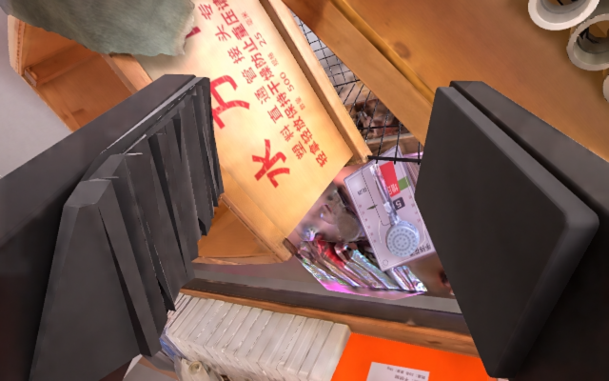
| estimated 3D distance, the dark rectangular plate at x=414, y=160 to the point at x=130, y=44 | 39.0 cm |
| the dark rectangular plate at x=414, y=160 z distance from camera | 52.9 cm |
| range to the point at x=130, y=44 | 35.5 cm |
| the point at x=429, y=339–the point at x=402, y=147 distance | 47.8 cm |
